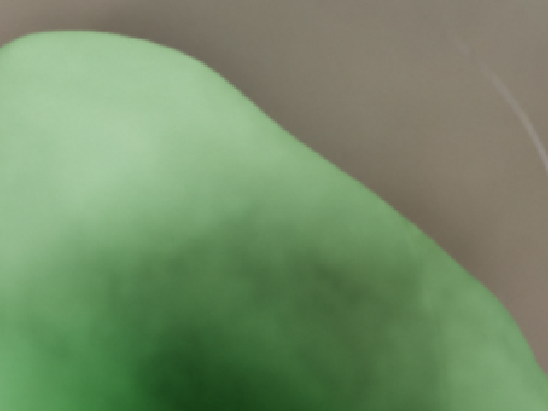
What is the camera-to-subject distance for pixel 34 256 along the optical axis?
0.198 ft

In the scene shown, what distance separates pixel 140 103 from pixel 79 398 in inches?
1.20

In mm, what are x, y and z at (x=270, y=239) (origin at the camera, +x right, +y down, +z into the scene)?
(0, 3, 61)

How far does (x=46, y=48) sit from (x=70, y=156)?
0.058ft

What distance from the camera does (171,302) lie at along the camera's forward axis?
56 millimetres

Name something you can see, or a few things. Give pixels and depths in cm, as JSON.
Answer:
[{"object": "green cloth", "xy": [116, 212], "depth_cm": 5.9}]

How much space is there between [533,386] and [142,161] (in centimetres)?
5.2

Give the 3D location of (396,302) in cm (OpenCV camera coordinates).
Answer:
(1.2, 0.9, 6.4)

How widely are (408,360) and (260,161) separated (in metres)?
0.02

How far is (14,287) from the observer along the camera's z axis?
0.06 meters

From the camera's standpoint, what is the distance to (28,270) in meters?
0.06

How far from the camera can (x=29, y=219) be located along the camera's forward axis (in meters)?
0.06

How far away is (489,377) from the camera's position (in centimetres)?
6.6

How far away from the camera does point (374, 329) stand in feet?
0.20

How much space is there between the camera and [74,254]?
0.06m
